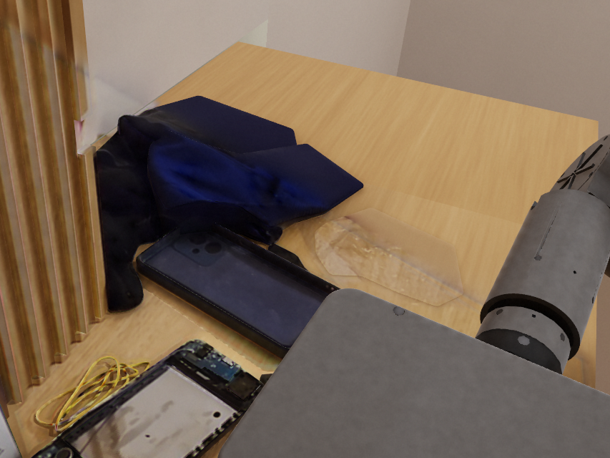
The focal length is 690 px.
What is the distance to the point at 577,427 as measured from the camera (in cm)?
28.0

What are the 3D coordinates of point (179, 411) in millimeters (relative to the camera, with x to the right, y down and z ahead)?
(-78, 113, 430)

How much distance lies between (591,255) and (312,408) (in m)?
0.168

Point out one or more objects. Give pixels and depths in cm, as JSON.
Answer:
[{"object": "coiled yellow cord", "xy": [74, 416], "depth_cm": 42.2}, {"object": "clear plastic sheet", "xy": [409, 259], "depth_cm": 59.3}, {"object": "dark phone case", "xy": [228, 290], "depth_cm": 53.4}]

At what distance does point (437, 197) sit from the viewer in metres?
0.691

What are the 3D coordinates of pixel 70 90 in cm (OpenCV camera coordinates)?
(-13.5, -7.9, 39.5)

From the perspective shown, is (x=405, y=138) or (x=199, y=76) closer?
(x=405, y=138)

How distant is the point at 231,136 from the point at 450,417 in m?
0.455

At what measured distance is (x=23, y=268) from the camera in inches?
15.71

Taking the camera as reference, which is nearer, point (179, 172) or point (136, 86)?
point (179, 172)

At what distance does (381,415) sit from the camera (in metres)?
0.282

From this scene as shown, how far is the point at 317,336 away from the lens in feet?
1.015

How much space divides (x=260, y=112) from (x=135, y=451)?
492mm

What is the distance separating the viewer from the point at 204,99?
734 mm

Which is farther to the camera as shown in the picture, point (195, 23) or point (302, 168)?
point (195, 23)

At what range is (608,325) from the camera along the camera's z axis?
1742 millimetres

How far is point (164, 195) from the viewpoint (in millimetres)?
575

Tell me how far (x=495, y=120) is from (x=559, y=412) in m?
0.625
